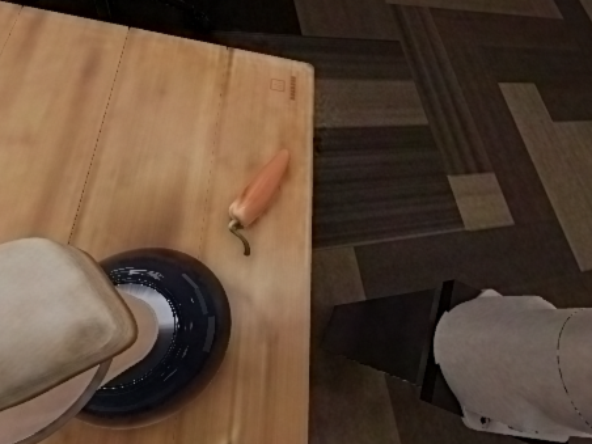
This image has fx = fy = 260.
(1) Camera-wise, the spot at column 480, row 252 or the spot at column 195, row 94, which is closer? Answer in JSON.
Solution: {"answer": "spot at column 195, row 94"}
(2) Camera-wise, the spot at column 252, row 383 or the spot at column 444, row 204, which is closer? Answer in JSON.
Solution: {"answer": "spot at column 252, row 383"}
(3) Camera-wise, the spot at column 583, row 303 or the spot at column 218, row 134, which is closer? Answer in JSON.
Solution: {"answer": "spot at column 218, row 134"}
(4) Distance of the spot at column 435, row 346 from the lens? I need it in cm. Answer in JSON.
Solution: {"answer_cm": 33.0}
